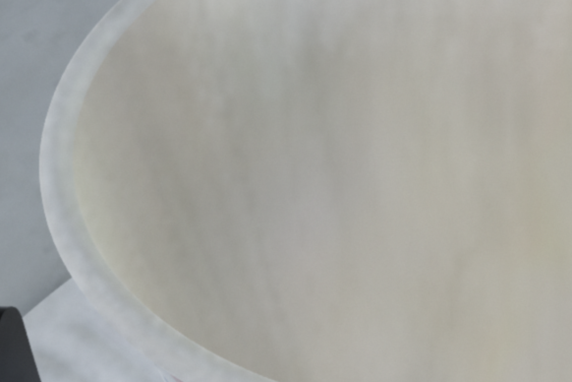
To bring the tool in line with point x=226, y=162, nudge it left.
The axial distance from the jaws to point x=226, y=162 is 26 millimeters.
